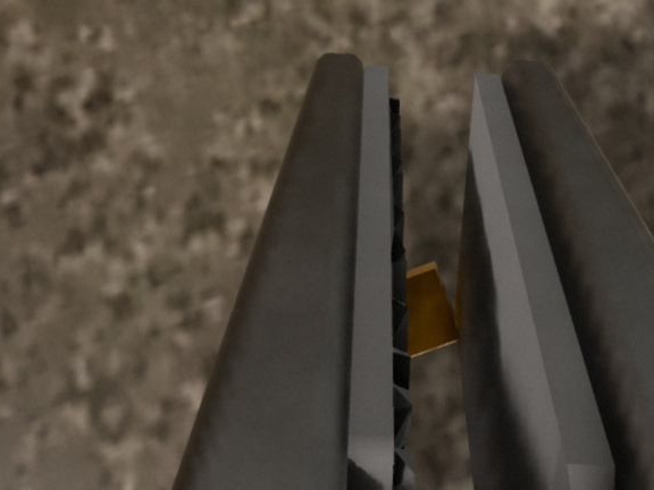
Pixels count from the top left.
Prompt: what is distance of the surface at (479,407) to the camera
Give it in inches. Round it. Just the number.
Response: 3

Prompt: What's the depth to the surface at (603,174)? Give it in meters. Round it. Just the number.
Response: 0.06

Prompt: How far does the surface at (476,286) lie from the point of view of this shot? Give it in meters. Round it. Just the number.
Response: 0.08

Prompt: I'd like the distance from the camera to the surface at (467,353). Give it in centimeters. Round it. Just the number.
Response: 8

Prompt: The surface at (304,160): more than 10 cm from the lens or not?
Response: no

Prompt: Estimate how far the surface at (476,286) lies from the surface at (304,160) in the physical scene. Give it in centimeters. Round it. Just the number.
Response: 2

